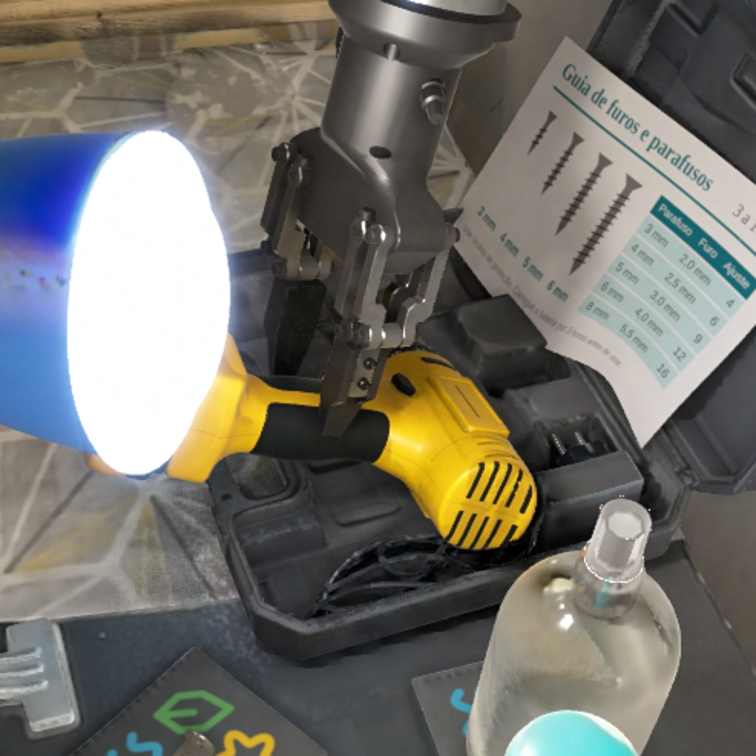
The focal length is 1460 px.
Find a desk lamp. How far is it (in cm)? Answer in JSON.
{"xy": [71, 270], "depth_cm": 36.2}
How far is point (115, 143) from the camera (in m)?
0.383
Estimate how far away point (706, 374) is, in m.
0.737
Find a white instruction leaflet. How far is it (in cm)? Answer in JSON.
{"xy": [631, 269], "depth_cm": 77.9}
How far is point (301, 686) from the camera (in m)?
0.689
